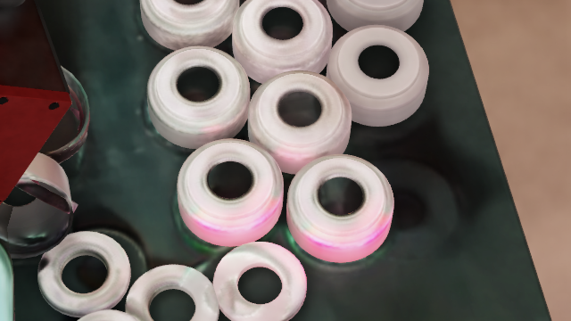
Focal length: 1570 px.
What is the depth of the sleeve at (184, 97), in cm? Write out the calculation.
Real span ≈ 6.7 cm
Edge pixels: (147, 97), (249, 97)
Span in pixels = 249 - 147 = 102 px
Distance from the camera = focal length × real span / span in pixels = 1570 × 6.7 / 102 = 103.1 cm
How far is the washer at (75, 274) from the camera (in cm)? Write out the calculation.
Real span ≈ 5.8 cm
Edge pixels: (39, 285), (128, 260)
Span in pixels = √((128 - 39)² + (285 - 260)²) = 92 px
Distance from the camera = focal length × real span / span in pixels = 1570 × 5.8 / 92 = 99.0 cm
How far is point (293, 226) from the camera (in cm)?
100.1
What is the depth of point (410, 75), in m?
1.043
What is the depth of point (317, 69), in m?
1.067
